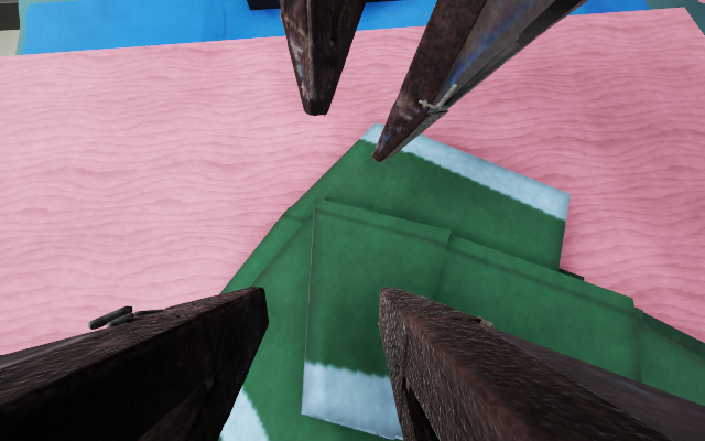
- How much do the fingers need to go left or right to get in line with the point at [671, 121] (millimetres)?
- right by 182 mm
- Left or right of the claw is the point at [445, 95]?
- right
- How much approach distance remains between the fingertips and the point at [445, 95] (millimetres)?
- approx. 15 mm
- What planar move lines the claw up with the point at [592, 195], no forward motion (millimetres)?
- right by 127 mm, up by 7 mm
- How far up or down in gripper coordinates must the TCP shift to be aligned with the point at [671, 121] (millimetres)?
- up by 41 mm
